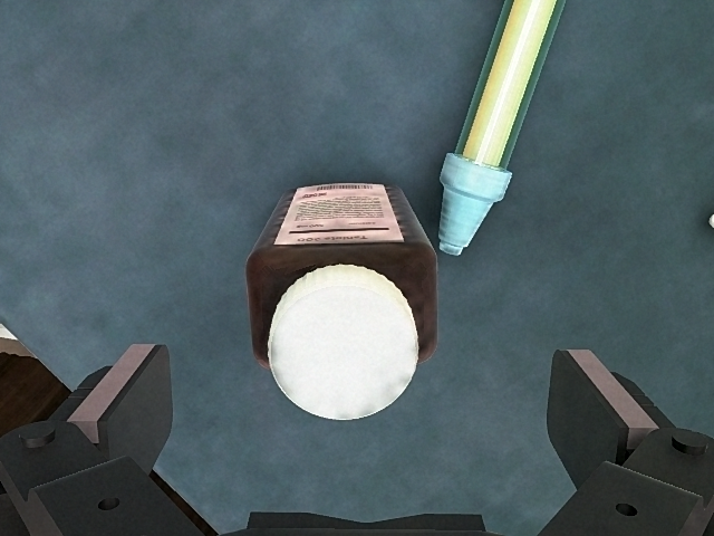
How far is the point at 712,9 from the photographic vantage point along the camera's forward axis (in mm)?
301

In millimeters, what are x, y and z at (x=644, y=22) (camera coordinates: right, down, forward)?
(132, -113, 302)

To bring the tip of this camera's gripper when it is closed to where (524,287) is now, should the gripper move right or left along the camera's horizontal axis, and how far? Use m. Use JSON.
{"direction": "right", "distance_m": 0.086}

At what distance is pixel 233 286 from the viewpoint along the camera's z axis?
334 millimetres

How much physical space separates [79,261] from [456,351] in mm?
198

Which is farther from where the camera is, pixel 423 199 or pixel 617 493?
pixel 423 199

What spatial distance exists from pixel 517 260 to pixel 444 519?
259mm

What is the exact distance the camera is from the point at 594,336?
0.347 meters

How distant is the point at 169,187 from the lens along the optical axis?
31.9 cm

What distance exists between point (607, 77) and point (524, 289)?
0.359 ft

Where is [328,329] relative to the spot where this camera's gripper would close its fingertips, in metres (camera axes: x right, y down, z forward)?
(-0.008, -0.009, 0.017)

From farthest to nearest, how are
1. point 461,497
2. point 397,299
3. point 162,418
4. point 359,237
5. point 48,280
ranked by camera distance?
point 461,497
point 48,280
point 359,237
point 397,299
point 162,418

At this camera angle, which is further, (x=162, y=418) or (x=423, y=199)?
(x=423, y=199)

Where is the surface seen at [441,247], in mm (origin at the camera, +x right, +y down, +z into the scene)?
(40, -10, 312)

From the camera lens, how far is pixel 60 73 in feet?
0.994

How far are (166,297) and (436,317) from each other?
0.177 m

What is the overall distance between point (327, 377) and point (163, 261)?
18.2 cm

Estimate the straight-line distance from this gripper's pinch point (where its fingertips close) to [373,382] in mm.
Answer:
22

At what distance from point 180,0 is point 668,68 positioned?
0.228 metres

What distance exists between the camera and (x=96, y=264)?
329mm

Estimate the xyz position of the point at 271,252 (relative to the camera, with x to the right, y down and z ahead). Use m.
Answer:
(-0.026, -0.005, 0.200)

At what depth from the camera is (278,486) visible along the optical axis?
369 mm

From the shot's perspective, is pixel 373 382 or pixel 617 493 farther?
pixel 373 382

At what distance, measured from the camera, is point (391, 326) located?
170 millimetres

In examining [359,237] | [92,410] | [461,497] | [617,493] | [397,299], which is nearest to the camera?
[617,493]

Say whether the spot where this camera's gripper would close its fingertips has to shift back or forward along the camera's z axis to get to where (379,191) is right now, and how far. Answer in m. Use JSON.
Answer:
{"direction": "forward", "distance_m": 0.140}

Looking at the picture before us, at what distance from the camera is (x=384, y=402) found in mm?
177
